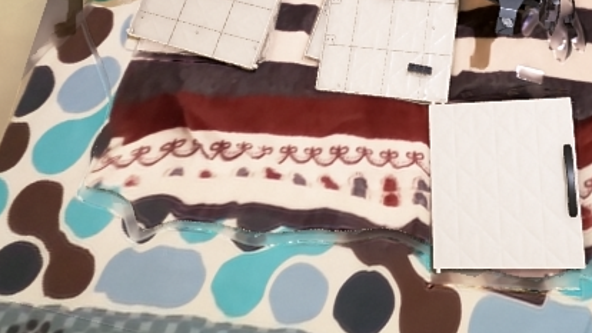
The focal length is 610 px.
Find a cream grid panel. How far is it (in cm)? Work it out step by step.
Pixel: (368, 56)
Endpoints: (327, 15), (456, 29)
Size in the image = √((456 − 327)² + (29 − 15)²) = 130 px
Physical size ≈ 24.6 cm
Distance from the camera = focal length × physical size ÷ size in the image = 610 × 24.6 ÷ 130 = 115.4 cm
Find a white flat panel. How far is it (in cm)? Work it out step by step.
Pixel: (481, 199)
Endpoints: (503, 101), (509, 268)
Size in the image = √((509 − 503)² + (268 − 101)²) = 167 px
Physical size ≈ 27.7 cm
Distance from the camera = focal length × physical size ÷ size in the image = 610 × 27.7 ÷ 167 = 101.2 cm
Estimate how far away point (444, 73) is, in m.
1.113
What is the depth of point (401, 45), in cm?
113.7
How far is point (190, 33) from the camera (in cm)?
119.6
